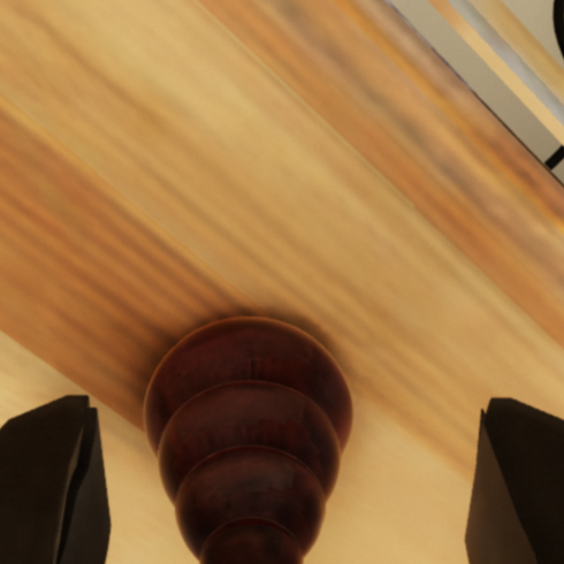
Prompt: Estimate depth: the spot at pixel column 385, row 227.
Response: 14 cm.

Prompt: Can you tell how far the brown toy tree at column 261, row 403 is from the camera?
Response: 12 cm.

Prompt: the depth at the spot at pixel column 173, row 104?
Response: 13 cm.

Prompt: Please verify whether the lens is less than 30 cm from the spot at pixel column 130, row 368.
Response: Yes.

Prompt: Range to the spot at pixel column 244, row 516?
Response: 11 cm.

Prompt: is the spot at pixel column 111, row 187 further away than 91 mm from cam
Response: Yes.

